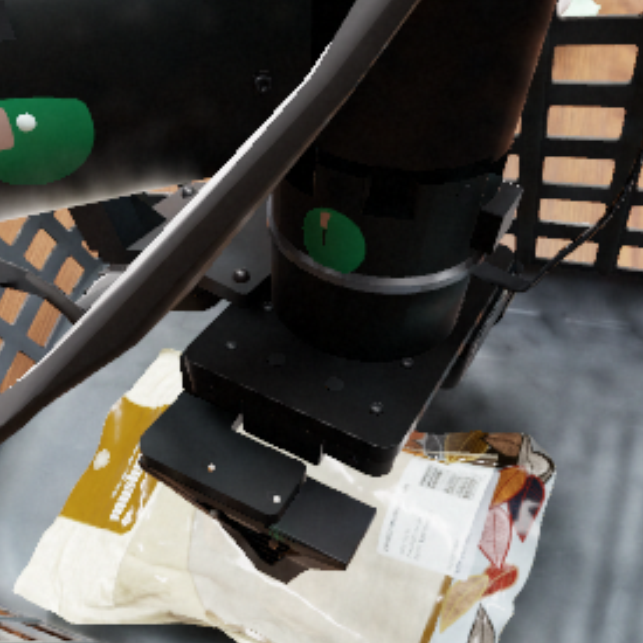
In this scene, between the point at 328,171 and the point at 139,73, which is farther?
the point at 328,171

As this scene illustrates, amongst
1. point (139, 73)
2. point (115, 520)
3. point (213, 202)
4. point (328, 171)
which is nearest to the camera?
point (213, 202)

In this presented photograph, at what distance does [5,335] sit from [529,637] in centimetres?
30.0

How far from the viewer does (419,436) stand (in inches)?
10.53

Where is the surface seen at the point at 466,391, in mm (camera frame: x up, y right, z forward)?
(-36, 70, 308)

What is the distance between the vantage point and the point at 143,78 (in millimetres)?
97

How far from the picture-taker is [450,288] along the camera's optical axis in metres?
0.169

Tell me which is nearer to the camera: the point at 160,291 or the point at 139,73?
the point at 160,291

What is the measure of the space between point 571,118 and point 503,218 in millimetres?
302

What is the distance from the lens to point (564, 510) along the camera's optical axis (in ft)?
0.872

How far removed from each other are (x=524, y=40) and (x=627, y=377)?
206 mm

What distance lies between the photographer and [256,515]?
16.6 cm

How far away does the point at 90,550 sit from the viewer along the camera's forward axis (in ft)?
0.893

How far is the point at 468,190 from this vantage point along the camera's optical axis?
0.485 ft

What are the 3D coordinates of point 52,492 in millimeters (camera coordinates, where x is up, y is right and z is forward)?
(-94, -147, 338)

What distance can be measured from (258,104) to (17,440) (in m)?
0.309

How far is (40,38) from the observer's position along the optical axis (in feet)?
0.292

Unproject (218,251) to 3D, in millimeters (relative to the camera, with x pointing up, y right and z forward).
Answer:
(5, -8, 49)

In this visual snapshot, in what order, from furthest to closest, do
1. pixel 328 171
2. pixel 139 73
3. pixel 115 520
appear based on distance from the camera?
pixel 115 520 → pixel 328 171 → pixel 139 73

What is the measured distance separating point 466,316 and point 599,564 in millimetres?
136

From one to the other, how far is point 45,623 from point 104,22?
28.3 centimetres

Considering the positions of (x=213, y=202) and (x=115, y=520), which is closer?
(x=213, y=202)

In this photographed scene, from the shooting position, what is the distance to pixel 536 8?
12.8 centimetres
